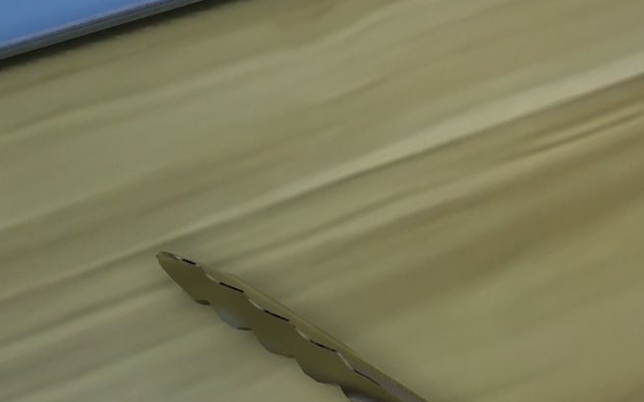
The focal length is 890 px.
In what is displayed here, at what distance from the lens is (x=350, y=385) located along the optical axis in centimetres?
25.3

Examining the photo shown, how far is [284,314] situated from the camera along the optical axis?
23.9cm

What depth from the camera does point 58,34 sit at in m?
0.32

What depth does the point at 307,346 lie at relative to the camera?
25.5 cm

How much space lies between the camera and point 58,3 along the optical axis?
336 millimetres

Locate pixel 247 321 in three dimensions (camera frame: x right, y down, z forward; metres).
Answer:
(-0.022, 0.035, 0.264)

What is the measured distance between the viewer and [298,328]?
0.23 m

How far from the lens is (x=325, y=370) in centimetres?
25.5

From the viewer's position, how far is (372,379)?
229 mm

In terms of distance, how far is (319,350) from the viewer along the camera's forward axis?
254mm
